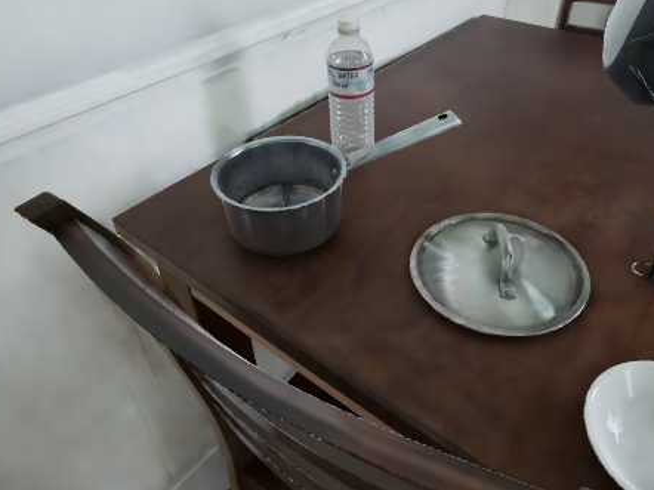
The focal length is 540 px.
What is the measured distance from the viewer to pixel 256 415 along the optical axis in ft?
1.421

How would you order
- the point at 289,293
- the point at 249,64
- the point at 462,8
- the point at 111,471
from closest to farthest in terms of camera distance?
the point at 289,293 < the point at 249,64 < the point at 111,471 < the point at 462,8

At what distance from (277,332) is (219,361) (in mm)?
244

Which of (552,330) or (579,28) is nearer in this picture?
(552,330)

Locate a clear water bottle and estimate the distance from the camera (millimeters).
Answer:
[349, 129], 744 millimeters

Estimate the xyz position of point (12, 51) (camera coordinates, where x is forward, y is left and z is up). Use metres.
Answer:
(0.564, 0.321, 0.200)

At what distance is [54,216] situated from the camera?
0.403m

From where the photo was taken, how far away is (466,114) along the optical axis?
86.6 cm

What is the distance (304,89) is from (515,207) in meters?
0.417

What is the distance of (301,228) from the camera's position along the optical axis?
23.38 inches

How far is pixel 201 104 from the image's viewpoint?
2.483ft

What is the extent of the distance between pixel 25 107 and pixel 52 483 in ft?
1.855

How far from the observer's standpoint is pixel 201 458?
1.106 metres

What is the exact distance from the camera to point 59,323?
29.14 inches

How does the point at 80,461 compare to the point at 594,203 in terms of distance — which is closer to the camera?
the point at 594,203

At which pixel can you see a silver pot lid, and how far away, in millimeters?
(508, 299), 543 millimeters

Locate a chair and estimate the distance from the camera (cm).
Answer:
(326, 449), 39.8 cm

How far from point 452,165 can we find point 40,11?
1.732 ft

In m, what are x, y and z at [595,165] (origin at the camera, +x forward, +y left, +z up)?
(0.734, -0.381, 0.113)

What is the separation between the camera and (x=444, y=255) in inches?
23.72
